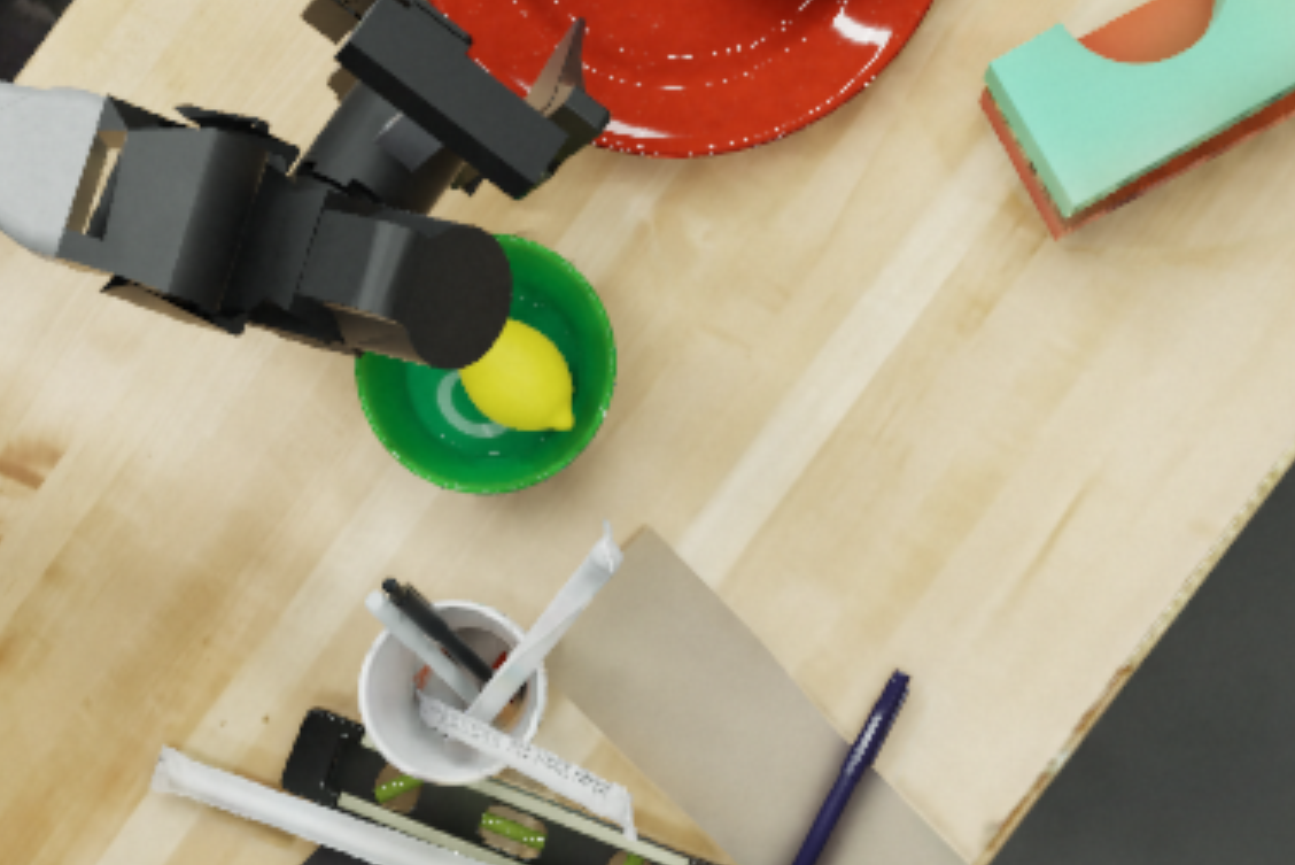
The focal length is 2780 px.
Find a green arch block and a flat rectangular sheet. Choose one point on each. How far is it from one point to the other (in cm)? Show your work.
Green arch block: at (1090, 115), depth: about 121.4 cm
Flat rectangular sheet: at (676, 632), depth: about 129.5 cm
Gap across the image: about 28.8 cm
Depth gap = 129.5 - 121.4 = 8.1 cm
Total distance = sqrt(gap across the image^2 + depth gap^2) = sqrt(28.8^2 + 8.1^2) = 29.9 cm
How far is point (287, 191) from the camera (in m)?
1.094
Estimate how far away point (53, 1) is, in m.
2.366
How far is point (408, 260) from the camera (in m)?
1.052
